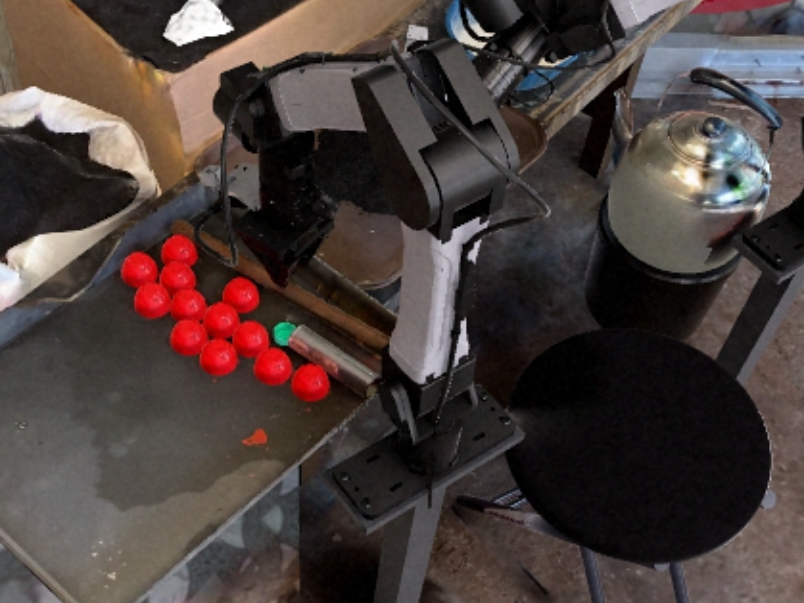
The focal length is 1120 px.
- the steel kettle at column 693, row 175 distance to camera: 1.54 metres
- the steel kettle at column 693, row 175 width across: 0.22 metres
- the brown wooden rod at column 338, row 323 / the black stool at column 613, row 444 distance: 0.33 metres
- spatial distance the scoop at column 212, row 24 to the steel kettle at column 693, row 175: 0.68 metres
